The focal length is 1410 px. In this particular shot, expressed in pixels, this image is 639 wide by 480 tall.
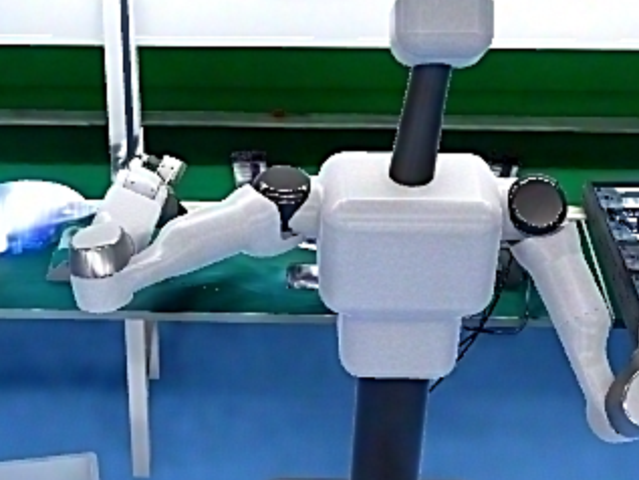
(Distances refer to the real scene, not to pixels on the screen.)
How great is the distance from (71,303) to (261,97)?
2.733 ft

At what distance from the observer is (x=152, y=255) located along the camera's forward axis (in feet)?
7.12

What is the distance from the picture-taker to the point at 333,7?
8.641 ft

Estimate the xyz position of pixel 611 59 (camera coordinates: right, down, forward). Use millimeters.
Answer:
(707, -440, 3468)

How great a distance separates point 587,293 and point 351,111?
107.2 cm

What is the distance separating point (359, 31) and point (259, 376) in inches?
49.42

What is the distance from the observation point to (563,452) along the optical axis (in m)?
3.49

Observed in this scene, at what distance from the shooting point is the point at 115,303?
2.12 meters

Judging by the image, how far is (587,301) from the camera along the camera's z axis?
7.520 ft

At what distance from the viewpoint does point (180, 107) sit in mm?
3225

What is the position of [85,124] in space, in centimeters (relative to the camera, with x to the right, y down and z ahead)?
(-53.0, -26.2, 315.9)

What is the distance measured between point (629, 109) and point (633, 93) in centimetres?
7.5

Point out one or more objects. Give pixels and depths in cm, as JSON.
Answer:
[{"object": "white post", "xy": [128, 69], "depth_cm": 267.4}]

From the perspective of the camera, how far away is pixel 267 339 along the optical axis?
3764 mm

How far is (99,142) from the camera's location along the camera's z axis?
310.9 cm
